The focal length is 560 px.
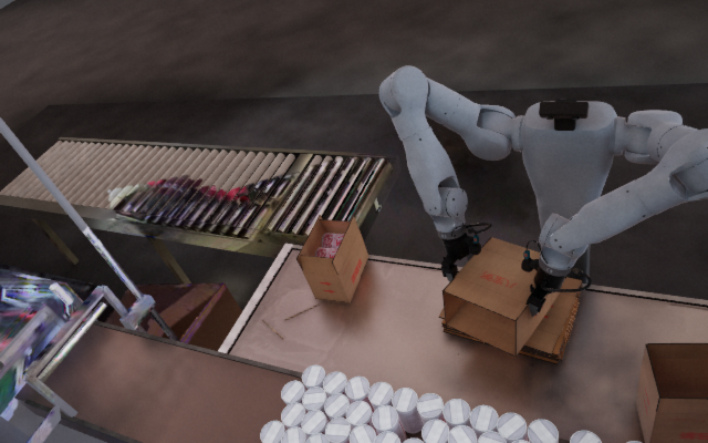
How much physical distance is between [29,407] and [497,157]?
175.3cm

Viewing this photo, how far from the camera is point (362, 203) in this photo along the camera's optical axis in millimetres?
2417

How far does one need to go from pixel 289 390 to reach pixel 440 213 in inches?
24.48

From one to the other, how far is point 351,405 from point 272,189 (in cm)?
147.5

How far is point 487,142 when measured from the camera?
148.1 centimetres

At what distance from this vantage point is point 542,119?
4.668ft

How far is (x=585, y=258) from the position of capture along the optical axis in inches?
66.41

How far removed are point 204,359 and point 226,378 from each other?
0.124 m

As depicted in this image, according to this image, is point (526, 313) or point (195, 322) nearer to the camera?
point (526, 313)

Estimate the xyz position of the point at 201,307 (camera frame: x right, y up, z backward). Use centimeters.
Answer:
(-74.6, -42.0, -273.4)

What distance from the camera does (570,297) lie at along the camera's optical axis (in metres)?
1.579

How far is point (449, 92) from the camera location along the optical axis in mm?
1455

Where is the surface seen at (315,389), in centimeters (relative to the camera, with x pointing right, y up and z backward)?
(-10.1, -44.4, -147.7)

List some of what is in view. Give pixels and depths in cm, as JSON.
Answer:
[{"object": "can", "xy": [298, 390], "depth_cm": 148.8}, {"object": "brown box", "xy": [342, 282], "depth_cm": 177.9}]

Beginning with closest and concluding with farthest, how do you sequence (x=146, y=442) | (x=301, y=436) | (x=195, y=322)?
(x=301, y=436) < (x=146, y=442) < (x=195, y=322)

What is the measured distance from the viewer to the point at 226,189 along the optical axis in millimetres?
2771

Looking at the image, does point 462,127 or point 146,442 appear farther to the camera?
point 146,442

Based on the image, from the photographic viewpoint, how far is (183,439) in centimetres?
161.0
